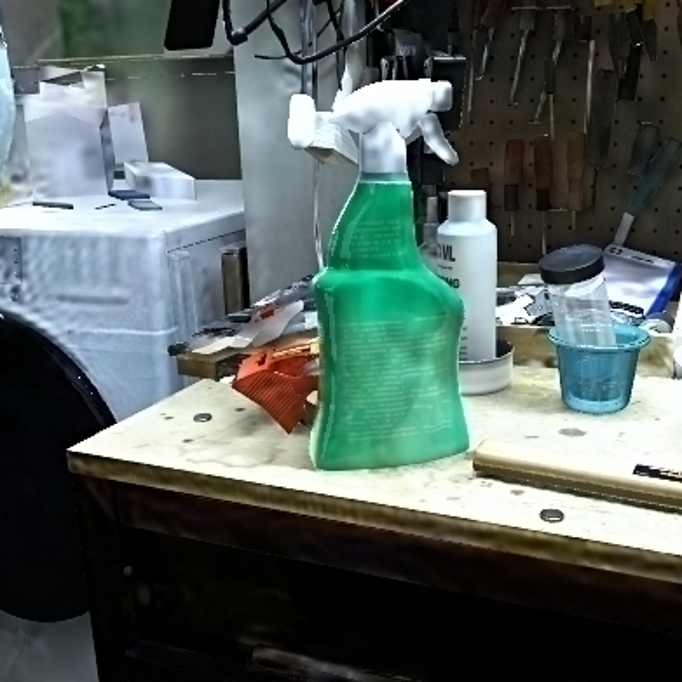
Given the orange tape dispenser @ 267,384 and the surface at 454,585, the farther one from the lens is the orange tape dispenser @ 267,384.
Given the surface at 334,65 and the blue container @ 593,370, the farther one from the lens is the surface at 334,65.
Given the surface at 222,555 and the surface at 658,81, the farther one from the lens is the surface at 658,81.
From the lens, the green spray bottle @ 412,389 is about 641 mm away.
The surface at 459,314 appears at a camera distance of 644 mm.
Looking through the camera, the surface at 586,515 is about 570 mm away.
